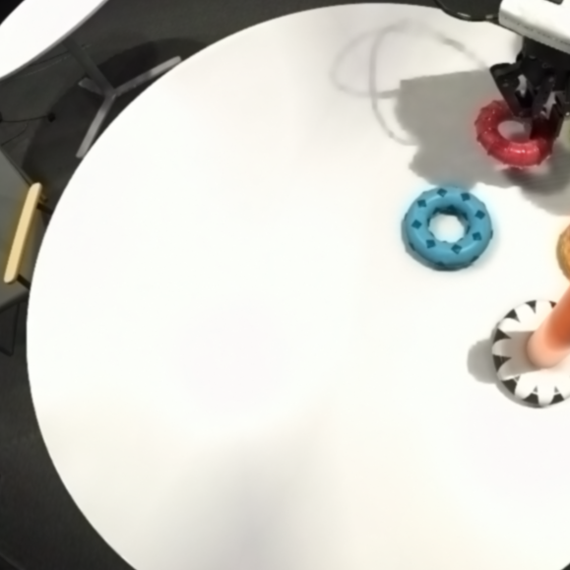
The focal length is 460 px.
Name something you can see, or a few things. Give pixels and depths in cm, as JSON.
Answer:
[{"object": "blue ring", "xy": [451, 196], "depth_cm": 47.6}, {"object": "ring stacking stand", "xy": [539, 356], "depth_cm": 36.7}, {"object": "red ring", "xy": [522, 151], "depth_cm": 43.0}]

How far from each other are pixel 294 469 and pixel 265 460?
0.108ft

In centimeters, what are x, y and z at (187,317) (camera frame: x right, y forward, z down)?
(-11.6, 53.8, 3.8)

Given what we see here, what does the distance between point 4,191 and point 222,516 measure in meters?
1.79

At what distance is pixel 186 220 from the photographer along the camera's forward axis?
23.46 inches

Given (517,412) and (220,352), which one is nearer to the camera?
(517,412)

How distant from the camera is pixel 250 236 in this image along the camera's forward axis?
1.828ft

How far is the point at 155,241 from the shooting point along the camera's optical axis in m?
0.60

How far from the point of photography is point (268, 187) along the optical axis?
22.78 inches

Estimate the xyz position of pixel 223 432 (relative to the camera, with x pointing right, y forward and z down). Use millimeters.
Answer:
(-65, 472, 158)

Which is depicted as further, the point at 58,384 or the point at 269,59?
the point at 269,59

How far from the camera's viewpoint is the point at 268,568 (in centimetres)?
40.2

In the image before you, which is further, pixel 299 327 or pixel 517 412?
pixel 299 327

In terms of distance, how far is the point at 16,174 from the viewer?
171.7 centimetres

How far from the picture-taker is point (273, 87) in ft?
2.14

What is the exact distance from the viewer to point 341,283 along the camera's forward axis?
1.645ft

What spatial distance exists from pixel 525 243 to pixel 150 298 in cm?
45.2
